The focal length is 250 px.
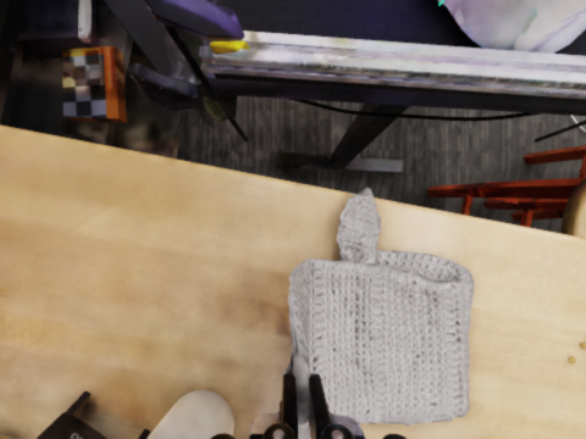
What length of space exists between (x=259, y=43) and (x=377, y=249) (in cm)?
20.8

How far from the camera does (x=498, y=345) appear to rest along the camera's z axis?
0.726ft

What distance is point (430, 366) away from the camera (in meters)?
0.212

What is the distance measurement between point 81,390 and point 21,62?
1.004 metres

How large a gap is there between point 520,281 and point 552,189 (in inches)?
25.94

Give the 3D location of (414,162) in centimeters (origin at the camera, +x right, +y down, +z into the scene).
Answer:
(56.6, -26.6, 120.0)

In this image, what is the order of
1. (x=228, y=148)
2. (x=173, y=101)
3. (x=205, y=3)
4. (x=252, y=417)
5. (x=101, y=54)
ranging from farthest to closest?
(x=228, y=148) > (x=101, y=54) > (x=173, y=101) > (x=252, y=417) > (x=205, y=3)

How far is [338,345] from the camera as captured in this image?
203mm

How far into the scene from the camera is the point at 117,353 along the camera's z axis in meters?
0.215

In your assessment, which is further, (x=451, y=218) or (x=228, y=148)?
(x=228, y=148)

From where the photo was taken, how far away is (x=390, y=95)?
0.279 m

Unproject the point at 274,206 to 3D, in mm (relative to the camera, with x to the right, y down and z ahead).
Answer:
(-17, -11, 220)

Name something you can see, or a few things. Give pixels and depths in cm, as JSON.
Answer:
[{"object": "checkered box", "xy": [101, 89], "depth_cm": 69.1}, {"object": "red-orange wooden stool", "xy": [581, 151], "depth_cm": 97.7}]

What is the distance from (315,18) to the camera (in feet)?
0.830

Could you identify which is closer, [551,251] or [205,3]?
[205,3]

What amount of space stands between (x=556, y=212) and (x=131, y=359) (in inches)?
56.10

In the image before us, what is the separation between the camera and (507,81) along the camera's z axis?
0.755 feet

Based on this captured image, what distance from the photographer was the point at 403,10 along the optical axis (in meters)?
0.255
